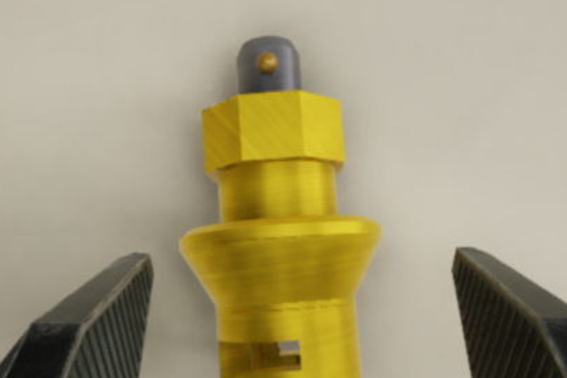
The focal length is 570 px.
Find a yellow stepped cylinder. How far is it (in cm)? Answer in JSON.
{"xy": [264, 238], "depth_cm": 10.4}
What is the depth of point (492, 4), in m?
0.142
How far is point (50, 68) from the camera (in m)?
0.144
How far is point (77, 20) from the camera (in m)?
0.143
